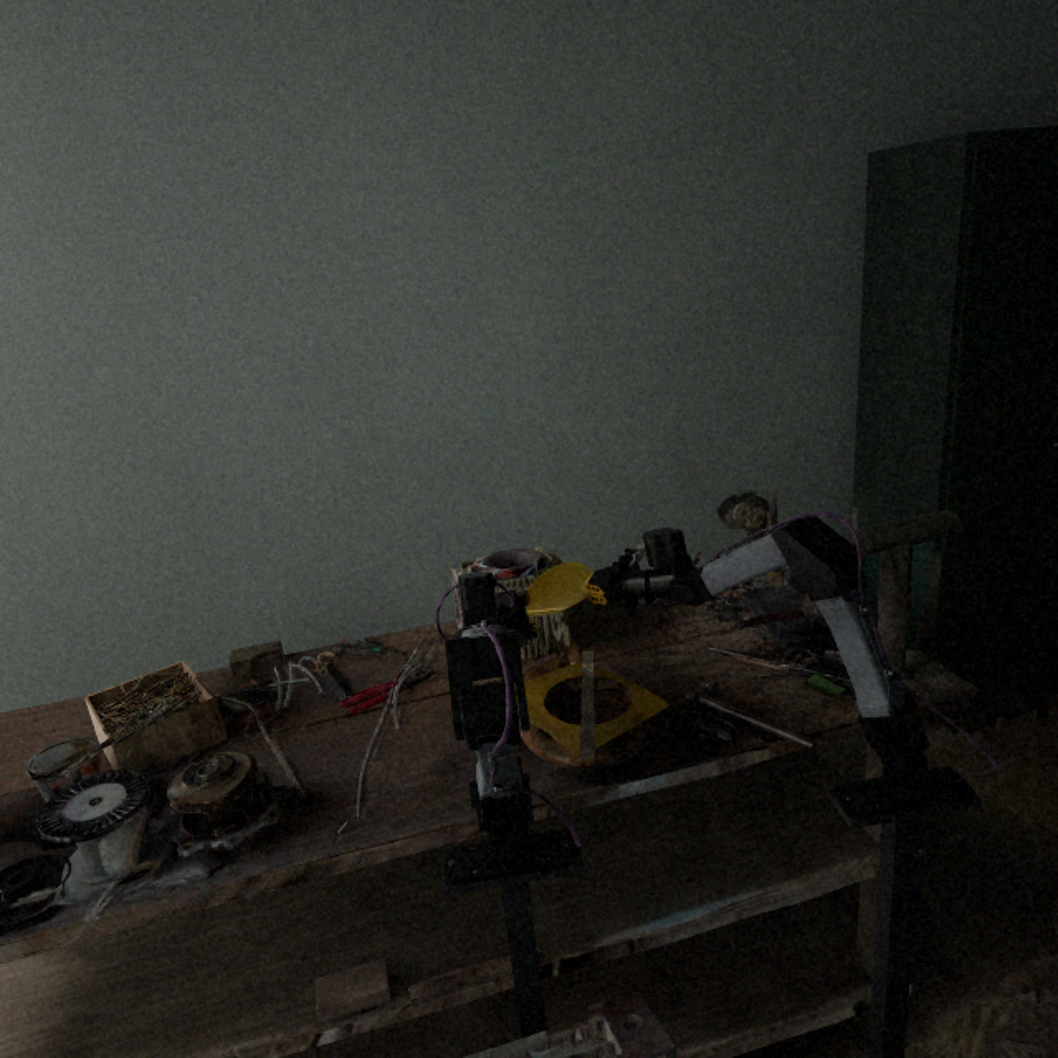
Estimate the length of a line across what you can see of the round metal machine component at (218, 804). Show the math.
Real span ≈ 15.8 cm
Edges: (192, 763), (243, 844)
Apparent span = √((243 − 192)² + (844 − 763)²) = 96 px
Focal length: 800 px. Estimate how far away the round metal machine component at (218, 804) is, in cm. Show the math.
Distance = focal length × real span ÷ apparent span = 800 × 15.8 ÷ 96 = 131.7 cm
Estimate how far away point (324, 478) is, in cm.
256.4
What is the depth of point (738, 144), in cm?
259.6
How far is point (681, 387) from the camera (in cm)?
279.8
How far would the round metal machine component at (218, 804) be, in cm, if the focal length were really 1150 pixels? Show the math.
Distance = focal length × real span ÷ apparent span = 1150 × 15.8 ÷ 96 = 189.3 cm
